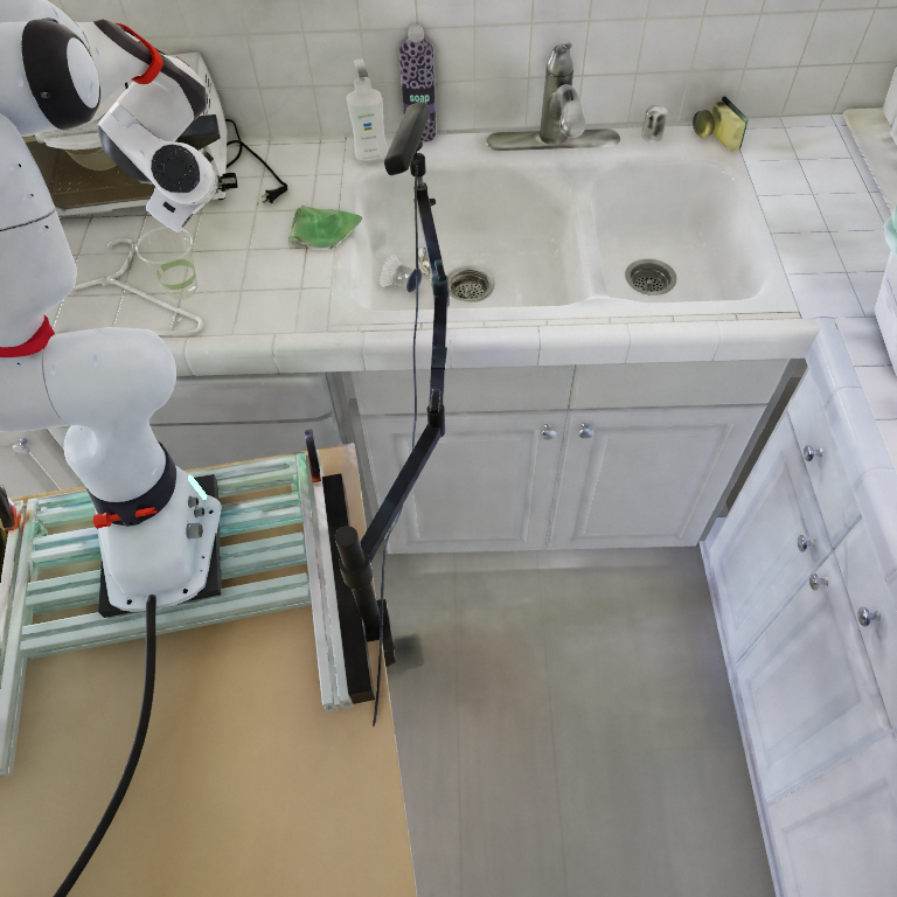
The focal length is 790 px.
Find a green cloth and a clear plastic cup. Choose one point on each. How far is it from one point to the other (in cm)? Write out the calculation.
Green cloth: at (306, 234), depth ≈ 152.2 cm
Clear plastic cup: at (175, 272), depth ≈ 138.6 cm
Difference in the image plane ≈ 23.1 cm
Depth difference = 152.2 - 138.6 = 13.6 cm
Distance = √(difference in the image plane² + depth difference²) = √(23.1² + 13.6²) = 26.8 cm
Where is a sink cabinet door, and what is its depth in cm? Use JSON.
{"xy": [606, 453], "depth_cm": 169.0}
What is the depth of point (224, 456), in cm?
164.0
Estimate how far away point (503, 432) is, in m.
1.630
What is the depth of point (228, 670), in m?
1.130
